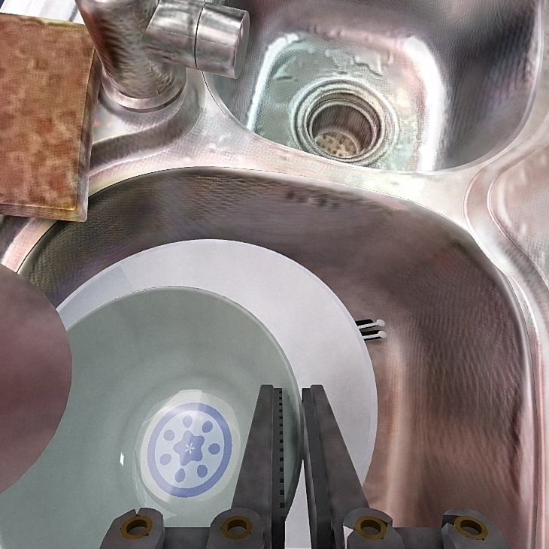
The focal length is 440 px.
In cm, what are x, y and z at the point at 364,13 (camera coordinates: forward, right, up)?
(48.8, 9.9, 28.8)

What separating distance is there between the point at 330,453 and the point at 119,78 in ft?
0.791

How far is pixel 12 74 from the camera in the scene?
0.260 metres

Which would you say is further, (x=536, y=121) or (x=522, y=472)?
(x=536, y=121)

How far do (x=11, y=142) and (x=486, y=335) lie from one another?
0.317m

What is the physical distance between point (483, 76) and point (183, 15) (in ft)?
1.004

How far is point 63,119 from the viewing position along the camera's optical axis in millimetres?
254

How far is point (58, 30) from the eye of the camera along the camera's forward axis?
27.1 centimetres

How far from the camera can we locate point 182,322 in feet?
0.626

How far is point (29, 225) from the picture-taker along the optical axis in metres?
0.268

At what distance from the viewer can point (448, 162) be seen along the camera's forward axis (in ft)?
1.460

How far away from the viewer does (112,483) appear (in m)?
0.188

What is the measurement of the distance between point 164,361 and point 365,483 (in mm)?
265

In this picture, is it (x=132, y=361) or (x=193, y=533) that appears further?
(x=132, y=361)

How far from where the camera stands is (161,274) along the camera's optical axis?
0.300 meters

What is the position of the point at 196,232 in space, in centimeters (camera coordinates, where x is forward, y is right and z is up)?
(36.5, -6.4, 3.5)

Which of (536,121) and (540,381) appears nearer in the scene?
(540,381)

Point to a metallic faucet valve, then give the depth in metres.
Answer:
[219,51], 0.232 metres
